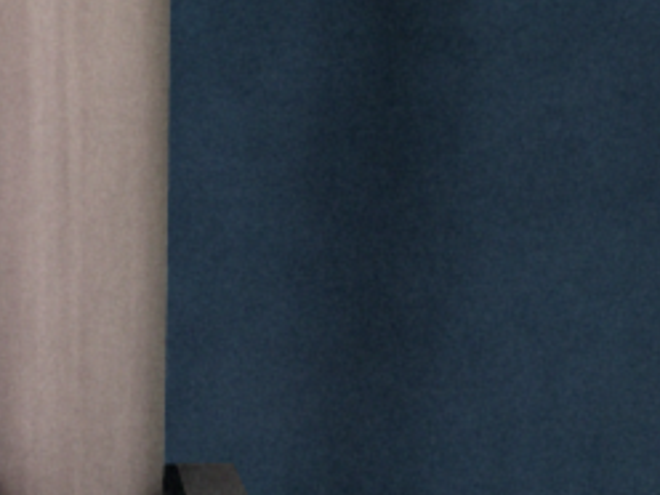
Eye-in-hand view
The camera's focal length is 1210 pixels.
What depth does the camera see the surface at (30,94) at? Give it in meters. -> About 0.088 meters.
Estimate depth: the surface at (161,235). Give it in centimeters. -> About 9.5 centimeters.
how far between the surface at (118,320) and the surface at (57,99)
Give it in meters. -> About 0.017 meters.
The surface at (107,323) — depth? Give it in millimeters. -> About 91 millimeters.
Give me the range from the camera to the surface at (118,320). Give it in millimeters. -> About 91 millimeters.
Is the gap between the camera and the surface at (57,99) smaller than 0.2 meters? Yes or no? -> Yes.
